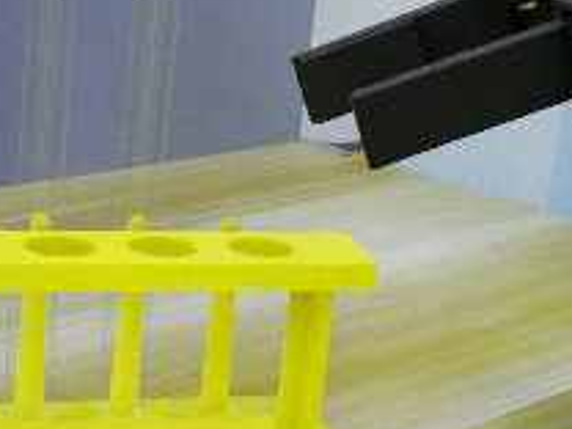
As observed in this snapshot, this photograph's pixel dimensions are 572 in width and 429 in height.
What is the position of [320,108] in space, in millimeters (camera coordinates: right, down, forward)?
(11, -35, 550)

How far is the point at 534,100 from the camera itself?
50.7 centimetres

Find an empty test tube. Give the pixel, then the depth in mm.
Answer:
(45,67), 536 mm

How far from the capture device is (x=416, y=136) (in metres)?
0.501

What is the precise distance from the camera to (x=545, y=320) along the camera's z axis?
777 mm

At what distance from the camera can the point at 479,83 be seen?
50.1 cm

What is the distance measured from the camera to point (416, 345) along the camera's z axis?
2.387ft

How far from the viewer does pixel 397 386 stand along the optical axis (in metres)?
0.677

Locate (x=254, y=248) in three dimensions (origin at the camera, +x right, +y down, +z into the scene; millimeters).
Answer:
(-10, 11, 551)

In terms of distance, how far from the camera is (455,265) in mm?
850

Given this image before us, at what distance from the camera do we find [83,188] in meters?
0.925
